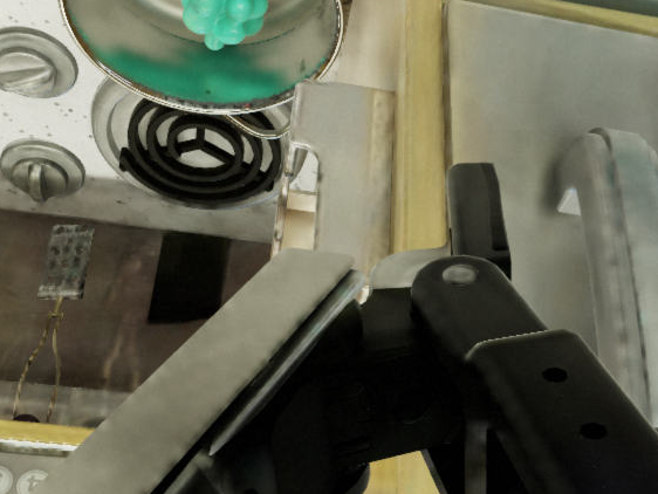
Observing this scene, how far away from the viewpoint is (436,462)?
0.127 m

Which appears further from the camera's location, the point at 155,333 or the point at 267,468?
the point at 155,333

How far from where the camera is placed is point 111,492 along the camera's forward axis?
8.6 cm

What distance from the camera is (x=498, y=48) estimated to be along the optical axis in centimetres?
31.6

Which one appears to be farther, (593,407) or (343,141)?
(343,141)

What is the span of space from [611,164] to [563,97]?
6.2 centimetres

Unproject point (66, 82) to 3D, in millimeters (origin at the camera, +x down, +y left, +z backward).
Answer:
(-98, 155, -622)

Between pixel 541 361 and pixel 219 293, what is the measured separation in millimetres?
624

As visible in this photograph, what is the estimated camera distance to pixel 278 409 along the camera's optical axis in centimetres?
10.7

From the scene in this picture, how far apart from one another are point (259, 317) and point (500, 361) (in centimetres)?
2.7

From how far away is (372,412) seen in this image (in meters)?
0.122

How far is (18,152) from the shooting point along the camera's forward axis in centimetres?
67.5

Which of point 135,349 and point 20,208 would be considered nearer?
point 135,349

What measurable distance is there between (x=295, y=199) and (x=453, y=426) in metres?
0.249

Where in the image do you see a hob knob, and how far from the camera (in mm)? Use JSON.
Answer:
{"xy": [9, 69], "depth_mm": 607}

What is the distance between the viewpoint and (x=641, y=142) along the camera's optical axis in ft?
0.841

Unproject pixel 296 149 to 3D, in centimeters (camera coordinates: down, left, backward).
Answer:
(-2.9, 1.0, -31.0)

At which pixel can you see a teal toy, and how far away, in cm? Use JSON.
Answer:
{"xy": [216, 1], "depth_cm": 49.9}

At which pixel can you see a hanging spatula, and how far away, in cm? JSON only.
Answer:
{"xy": [63, 279], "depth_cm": 63.4}

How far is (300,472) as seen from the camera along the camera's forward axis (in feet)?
0.378
